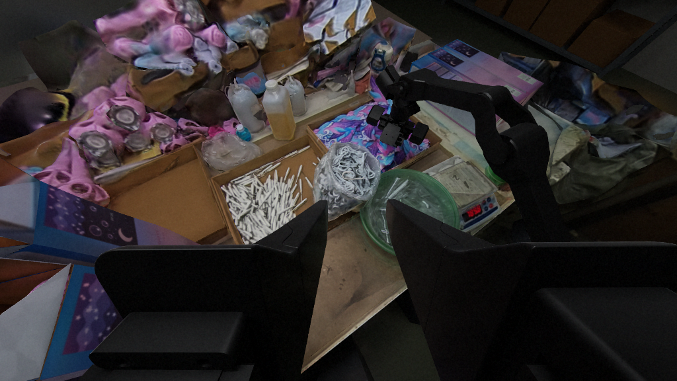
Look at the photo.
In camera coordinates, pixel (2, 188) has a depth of 0.217 m.
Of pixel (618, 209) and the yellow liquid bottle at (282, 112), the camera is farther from pixel (618, 209).
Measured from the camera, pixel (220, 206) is 0.645 m away.
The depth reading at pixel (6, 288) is 0.209 m.
